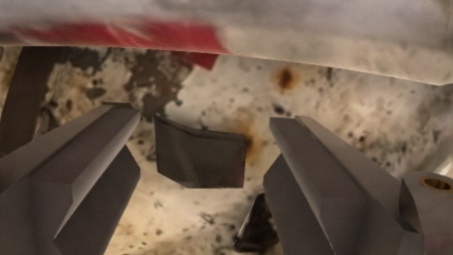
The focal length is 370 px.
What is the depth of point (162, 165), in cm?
11.5
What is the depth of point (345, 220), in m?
0.05
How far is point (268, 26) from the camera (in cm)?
7.2
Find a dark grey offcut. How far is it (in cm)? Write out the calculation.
Pixel: (218, 161)
Edges: (155, 147), (245, 167)
Span in the image = √((245 − 155)² + (167 − 147)²) = 92 px
Physical span ≈ 2.8 cm
Depth = focal length × physical span ÷ span in the image = 370 × 2.8 ÷ 92 = 11.3 cm
